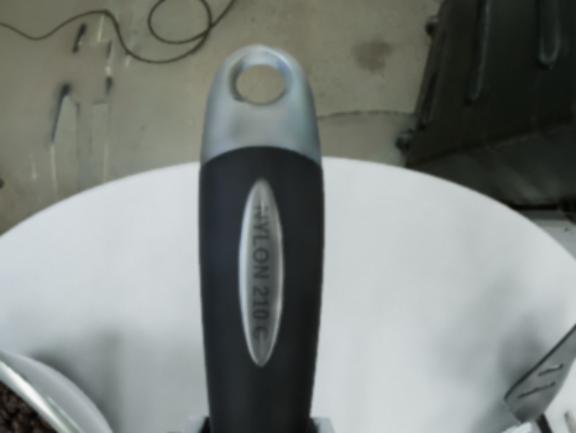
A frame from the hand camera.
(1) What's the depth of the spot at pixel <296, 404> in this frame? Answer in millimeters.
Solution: 69 mm
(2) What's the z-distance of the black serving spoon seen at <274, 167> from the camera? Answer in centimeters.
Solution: 7.2 cm
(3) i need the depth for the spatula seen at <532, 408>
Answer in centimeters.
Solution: 17.7 cm
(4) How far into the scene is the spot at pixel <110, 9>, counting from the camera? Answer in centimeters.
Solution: 87.4 cm
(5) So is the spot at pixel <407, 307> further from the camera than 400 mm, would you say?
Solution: nope
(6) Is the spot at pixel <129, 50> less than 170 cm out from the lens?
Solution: yep
